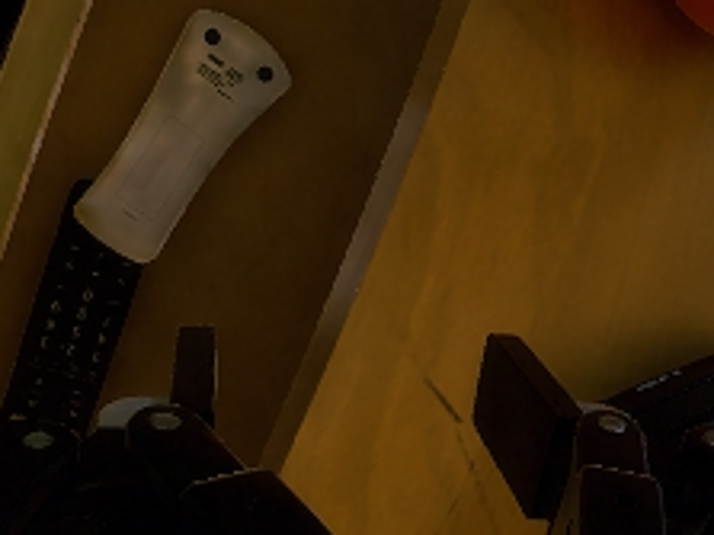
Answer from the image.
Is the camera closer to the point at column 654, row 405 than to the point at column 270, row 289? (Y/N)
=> Y
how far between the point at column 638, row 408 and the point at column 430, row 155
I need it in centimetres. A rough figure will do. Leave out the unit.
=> 12
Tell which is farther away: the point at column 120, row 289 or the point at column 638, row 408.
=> point at column 120, row 289
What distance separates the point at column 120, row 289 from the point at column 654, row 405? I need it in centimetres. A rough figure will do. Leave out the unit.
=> 28
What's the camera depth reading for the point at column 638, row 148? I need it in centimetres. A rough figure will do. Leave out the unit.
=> 28
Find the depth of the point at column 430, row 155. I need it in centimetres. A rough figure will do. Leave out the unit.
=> 25
